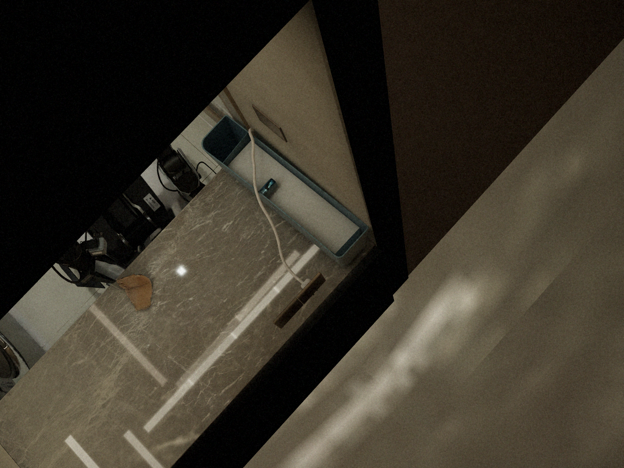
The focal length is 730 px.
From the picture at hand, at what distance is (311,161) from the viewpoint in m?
1.748

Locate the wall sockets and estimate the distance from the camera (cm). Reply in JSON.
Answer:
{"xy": [315, 283], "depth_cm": 185.0}

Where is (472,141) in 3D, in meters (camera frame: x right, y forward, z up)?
(0.659, 3.001, 0.380)

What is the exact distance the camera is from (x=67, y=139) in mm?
698

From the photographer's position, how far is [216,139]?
208.1 centimetres

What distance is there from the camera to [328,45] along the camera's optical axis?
3.229 ft

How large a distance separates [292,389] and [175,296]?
23.49 inches

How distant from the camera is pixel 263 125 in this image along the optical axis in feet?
6.068

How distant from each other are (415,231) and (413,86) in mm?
636

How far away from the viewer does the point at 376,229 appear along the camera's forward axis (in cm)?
192.2

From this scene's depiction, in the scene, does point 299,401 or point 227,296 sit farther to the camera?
point 299,401

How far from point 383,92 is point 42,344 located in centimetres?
229.6

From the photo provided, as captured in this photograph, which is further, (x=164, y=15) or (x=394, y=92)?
(x=394, y=92)

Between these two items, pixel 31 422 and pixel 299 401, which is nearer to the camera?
pixel 31 422

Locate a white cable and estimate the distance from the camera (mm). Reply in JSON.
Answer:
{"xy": [271, 222], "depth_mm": 1957}

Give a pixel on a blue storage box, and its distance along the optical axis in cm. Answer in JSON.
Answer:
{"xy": [355, 248], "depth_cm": 195.5}

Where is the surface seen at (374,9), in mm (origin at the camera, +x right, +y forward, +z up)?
(87, 1016, 313)

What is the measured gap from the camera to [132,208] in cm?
281.4

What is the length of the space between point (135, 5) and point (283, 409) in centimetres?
213.5

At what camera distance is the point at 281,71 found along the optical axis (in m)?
1.267
